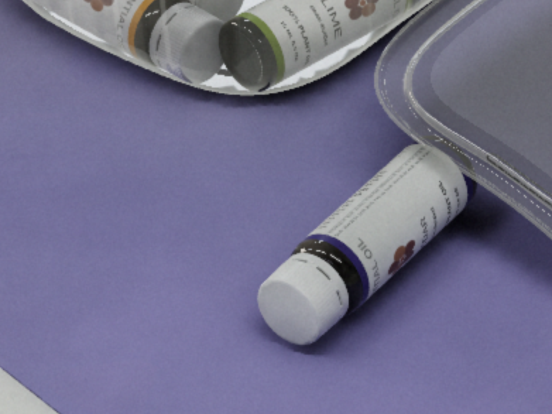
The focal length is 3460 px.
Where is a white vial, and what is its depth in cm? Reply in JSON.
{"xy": [414, 195], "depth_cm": 96.3}
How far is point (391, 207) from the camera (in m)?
0.958
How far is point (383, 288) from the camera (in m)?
0.967
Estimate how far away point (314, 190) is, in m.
1.006
